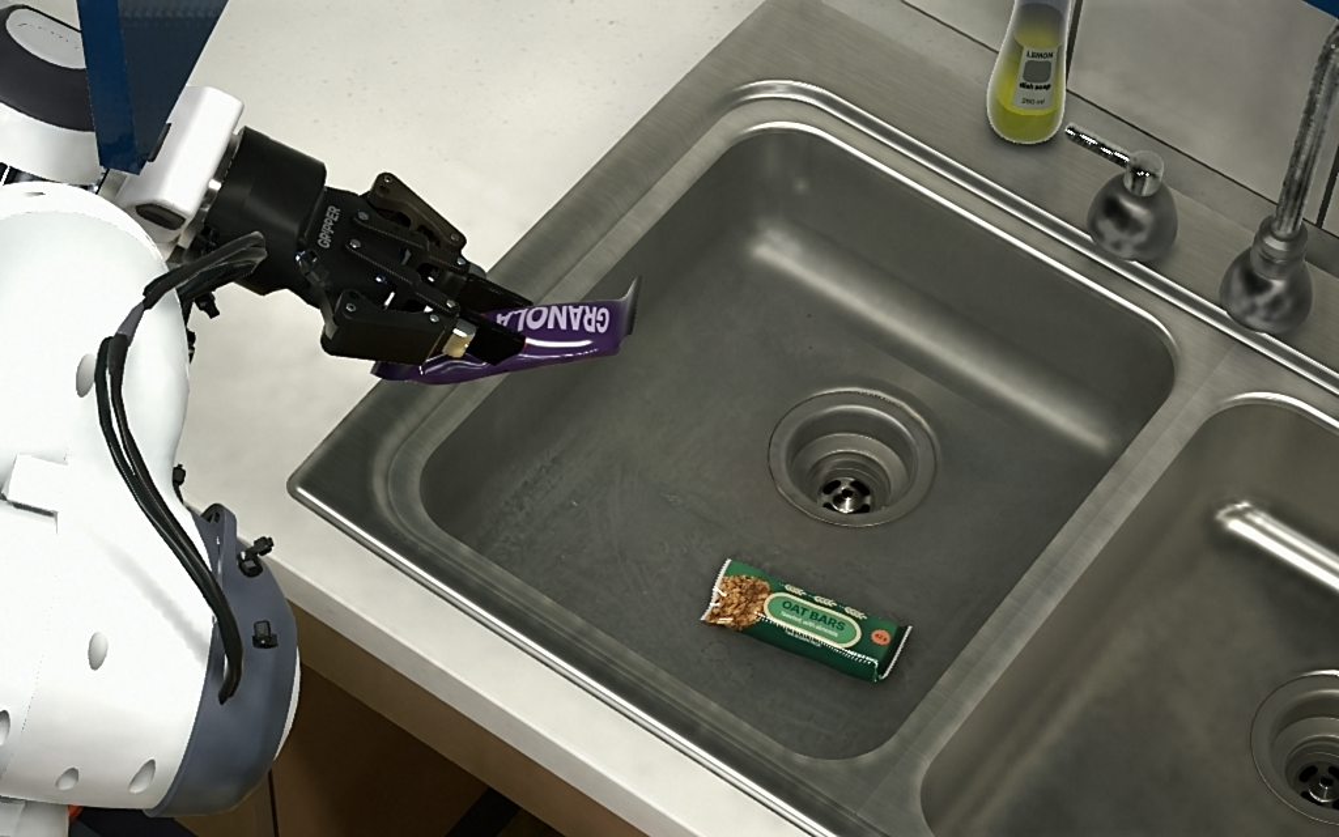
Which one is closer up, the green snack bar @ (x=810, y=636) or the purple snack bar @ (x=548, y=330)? purple snack bar
